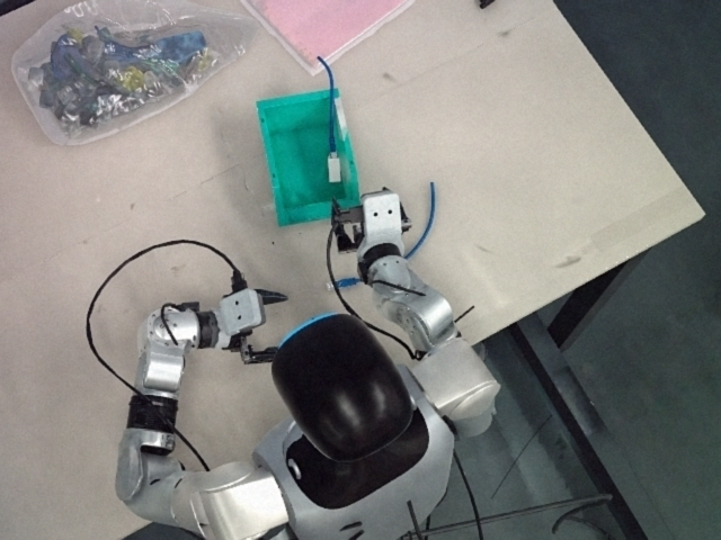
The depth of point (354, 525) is 4ft.
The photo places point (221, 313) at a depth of 5ft.
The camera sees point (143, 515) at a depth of 4ft.
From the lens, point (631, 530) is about 7ft away.
